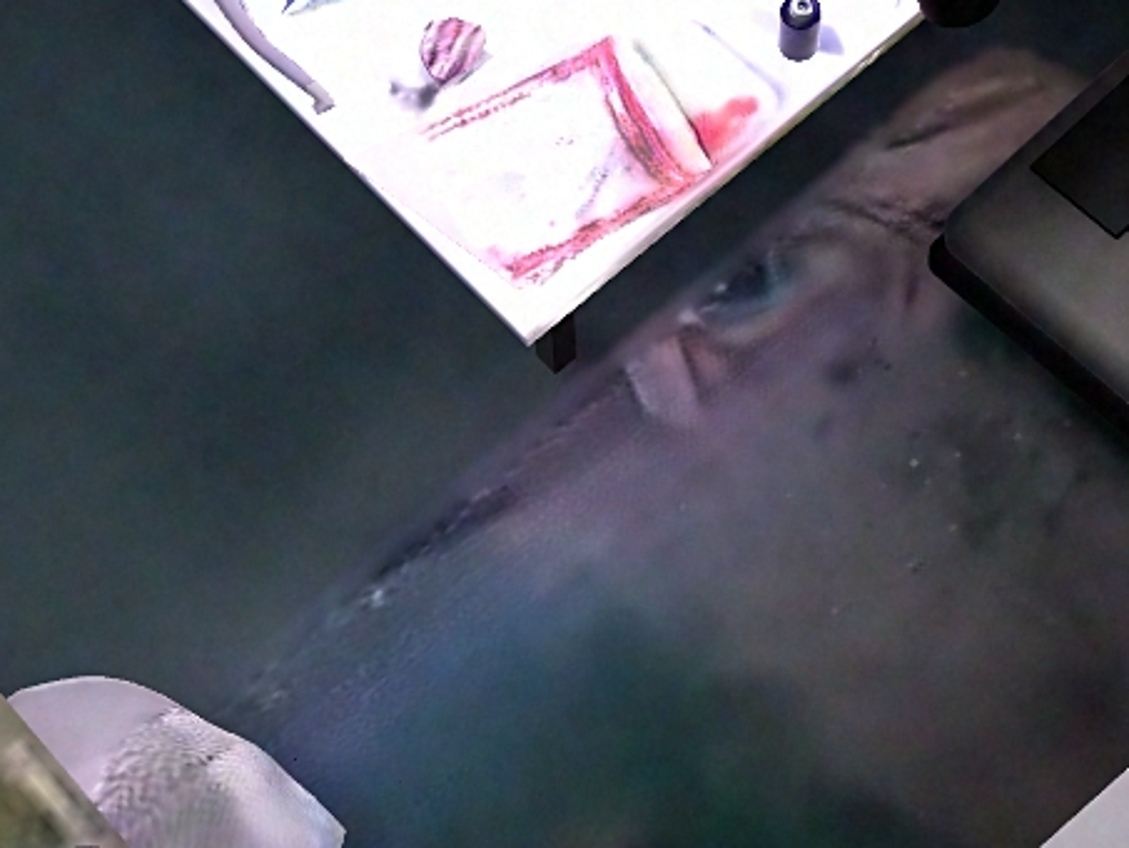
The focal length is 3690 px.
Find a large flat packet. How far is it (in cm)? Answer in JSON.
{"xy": [527, 200], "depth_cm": 431.1}
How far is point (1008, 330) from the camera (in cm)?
482.0
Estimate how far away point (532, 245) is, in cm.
428.3
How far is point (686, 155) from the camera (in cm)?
431.3
